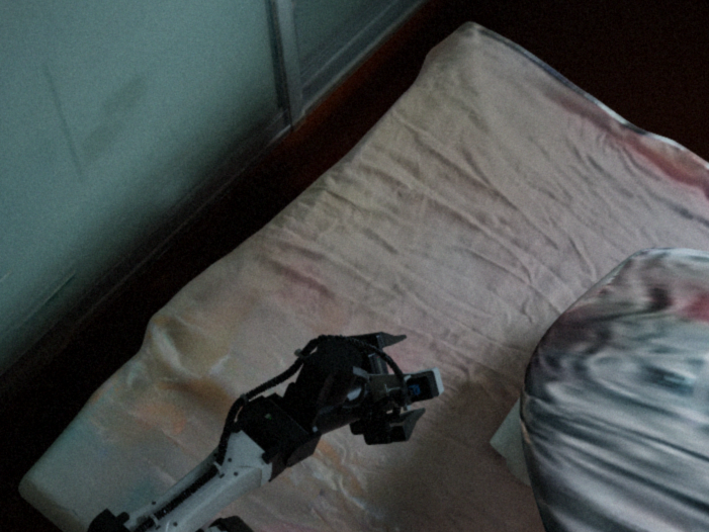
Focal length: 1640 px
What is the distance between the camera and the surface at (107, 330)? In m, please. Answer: 2.89
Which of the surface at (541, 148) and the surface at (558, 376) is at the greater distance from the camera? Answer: surface at (541, 148)
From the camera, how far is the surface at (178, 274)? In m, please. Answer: 2.95
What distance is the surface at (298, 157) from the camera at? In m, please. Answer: 3.06
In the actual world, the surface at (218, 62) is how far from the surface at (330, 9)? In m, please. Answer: 0.38
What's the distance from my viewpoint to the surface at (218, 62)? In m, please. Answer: 2.74
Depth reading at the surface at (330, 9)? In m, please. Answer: 3.04
